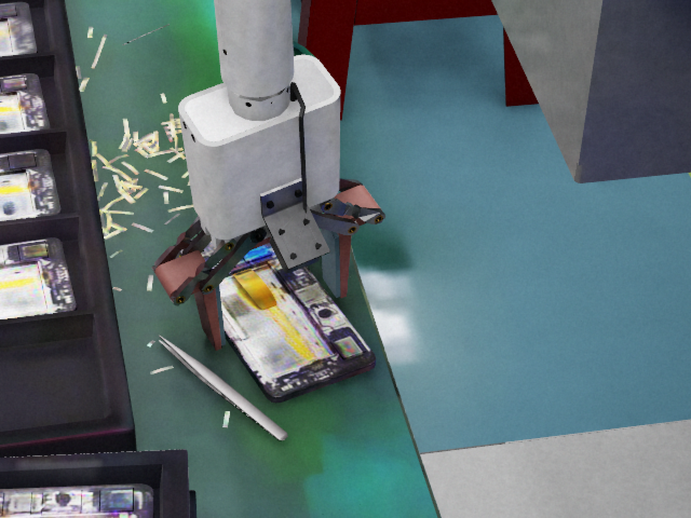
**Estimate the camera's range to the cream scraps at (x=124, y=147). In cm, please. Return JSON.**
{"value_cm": 123.8}

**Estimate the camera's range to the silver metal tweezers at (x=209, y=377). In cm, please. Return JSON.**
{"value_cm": 106.1}

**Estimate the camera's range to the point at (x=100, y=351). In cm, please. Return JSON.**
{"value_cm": 104.7}

